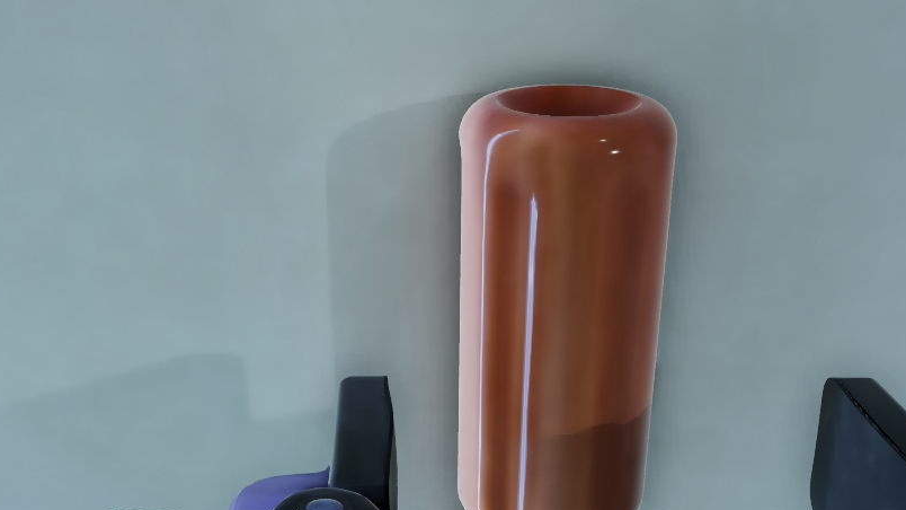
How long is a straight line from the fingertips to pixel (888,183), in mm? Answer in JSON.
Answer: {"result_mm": 59}
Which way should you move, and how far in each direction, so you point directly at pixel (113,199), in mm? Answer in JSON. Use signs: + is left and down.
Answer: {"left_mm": 76, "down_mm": -28}
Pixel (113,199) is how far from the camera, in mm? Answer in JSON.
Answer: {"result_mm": 185}
